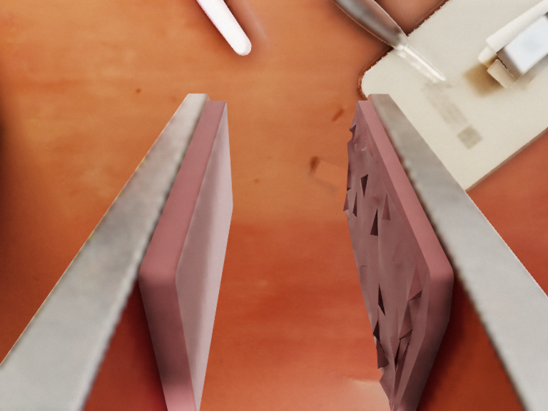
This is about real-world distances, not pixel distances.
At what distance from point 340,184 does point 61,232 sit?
14.0cm

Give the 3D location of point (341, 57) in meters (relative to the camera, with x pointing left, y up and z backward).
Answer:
(-0.031, 0.067, -0.198)

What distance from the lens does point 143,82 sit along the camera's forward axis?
0.202 metres

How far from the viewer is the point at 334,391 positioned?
23.6cm

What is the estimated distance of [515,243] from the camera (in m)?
0.216

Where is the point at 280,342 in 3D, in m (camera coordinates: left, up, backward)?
(-0.003, -0.072, -0.230)

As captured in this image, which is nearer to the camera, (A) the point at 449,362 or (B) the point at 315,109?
(A) the point at 449,362

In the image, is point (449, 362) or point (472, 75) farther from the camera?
point (472, 75)

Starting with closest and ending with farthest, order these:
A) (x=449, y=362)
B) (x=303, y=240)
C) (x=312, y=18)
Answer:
1. (x=449, y=362)
2. (x=312, y=18)
3. (x=303, y=240)

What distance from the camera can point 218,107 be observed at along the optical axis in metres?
0.068

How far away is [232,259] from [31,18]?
5.66 inches

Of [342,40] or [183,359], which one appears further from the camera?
[342,40]

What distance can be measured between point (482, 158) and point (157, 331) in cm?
19.9

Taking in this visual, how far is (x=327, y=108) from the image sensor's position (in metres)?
0.204

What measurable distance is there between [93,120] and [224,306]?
11.2 cm

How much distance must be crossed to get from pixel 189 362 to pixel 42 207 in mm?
204

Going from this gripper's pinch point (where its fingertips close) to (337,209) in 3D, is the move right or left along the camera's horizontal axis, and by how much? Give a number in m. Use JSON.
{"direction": "right", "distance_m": 0.029}

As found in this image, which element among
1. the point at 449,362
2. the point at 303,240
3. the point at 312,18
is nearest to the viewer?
the point at 449,362

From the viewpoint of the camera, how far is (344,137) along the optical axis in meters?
0.206

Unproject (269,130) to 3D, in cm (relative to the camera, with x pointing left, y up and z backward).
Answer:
(0.2, 3.5, -20.6)

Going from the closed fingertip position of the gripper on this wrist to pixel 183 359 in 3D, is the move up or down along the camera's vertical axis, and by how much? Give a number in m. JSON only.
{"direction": "down", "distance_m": 0.023}

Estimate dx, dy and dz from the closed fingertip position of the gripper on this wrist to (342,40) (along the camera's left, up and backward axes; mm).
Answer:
(-28, 66, -119)

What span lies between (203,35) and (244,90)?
0.030 metres

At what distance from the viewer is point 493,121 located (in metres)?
0.200

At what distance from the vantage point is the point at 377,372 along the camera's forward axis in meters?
0.233

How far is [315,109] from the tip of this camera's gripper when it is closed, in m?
0.132

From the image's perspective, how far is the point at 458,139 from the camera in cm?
20.2
